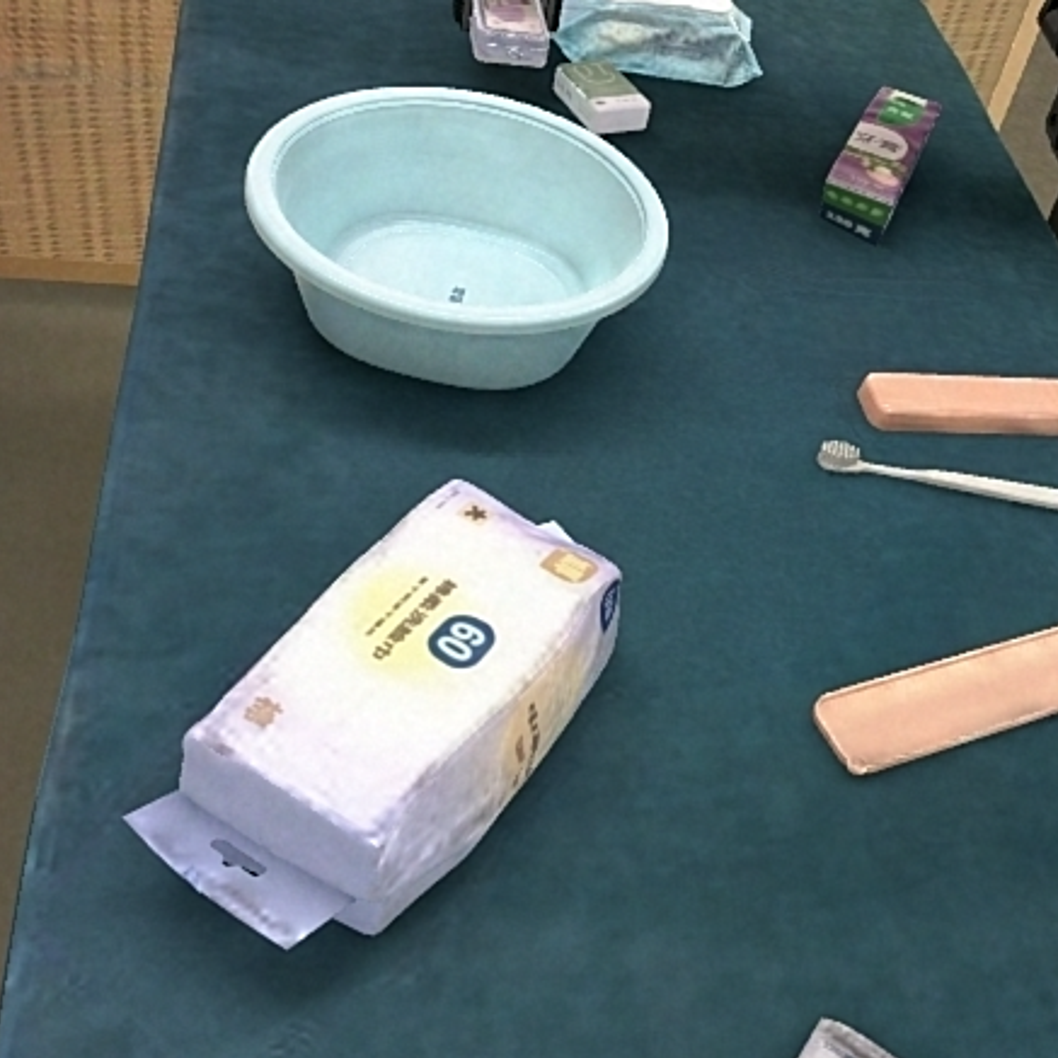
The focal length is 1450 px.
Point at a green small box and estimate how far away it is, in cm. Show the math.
Position in the image: (584, 81)
Opposite edges: (566, 63), (634, 130)
Size in pixels = √((634 − 566)² + (130 − 63)²) = 95 px
True size ≈ 8.0 cm
Depth = focal length × true size / size in pixels = 1450 × 8.0 / 95 = 122.1 cm
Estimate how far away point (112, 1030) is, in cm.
58.1
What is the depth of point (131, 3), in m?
1.725
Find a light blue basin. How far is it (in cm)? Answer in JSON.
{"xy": [468, 289], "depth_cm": 96.4}
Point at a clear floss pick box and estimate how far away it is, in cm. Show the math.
Position in the image: (514, 42)
Opposite edges: (470, 33), (548, 33)
Size in pixels = 548 − 470 = 78 px
True size ≈ 6.1 cm
Depth = focal length × true size / size in pixels = 1450 × 6.1 / 78 = 113.4 cm
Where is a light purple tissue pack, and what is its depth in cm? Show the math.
Position in the image: (495, 679)
Opposite edges: (218, 904), (574, 542)
Size in pixels = √((574 − 218)² + (904 − 542)²) = 508 px
True size ≈ 23.7 cm
Depth = focal length × true size / size in pixels = 1450 × 23.7 / 508 = 67.6 cm
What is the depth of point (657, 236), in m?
0.906
